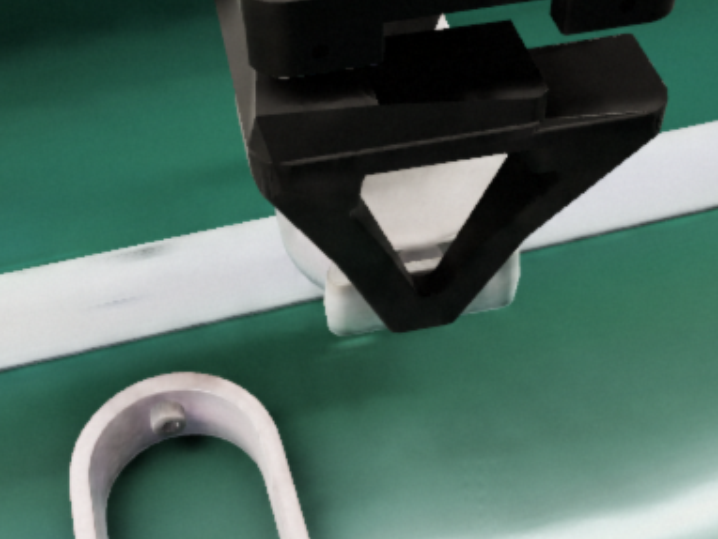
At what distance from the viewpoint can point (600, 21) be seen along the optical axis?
0.16 meters

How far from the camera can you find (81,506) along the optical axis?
26.3 centimetres

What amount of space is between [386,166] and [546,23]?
29.4 centimetres

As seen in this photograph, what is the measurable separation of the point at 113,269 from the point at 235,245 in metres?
0.04

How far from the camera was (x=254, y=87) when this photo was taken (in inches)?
6.43

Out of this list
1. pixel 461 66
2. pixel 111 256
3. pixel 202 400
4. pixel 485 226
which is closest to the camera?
pixel 461 66

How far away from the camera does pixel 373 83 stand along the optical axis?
170 mm

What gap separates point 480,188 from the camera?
0.796 ft

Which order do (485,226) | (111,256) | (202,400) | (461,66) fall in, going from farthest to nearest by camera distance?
(111,256) → (202,400) → (485,226) → (461,66)

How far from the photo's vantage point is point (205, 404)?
0.29m

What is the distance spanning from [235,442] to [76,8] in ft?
0.80

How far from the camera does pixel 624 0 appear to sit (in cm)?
16.3

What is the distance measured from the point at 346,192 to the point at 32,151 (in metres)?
0.25

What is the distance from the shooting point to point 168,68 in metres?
0.43

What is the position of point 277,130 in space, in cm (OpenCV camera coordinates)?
(-1.2, -2.0, 16.2)

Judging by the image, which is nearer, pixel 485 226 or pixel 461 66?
pixel 461 66

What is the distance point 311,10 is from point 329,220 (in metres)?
0.04

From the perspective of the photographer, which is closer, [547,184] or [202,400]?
[547,184]

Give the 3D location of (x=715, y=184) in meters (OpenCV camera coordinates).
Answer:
(0.114, -0.027, 0.361)

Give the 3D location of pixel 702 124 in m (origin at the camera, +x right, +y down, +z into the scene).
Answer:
(0.117, -0.049, 0.382)

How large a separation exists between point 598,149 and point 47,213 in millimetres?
244

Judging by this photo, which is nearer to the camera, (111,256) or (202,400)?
(202,400)

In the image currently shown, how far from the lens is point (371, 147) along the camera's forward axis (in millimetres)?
168
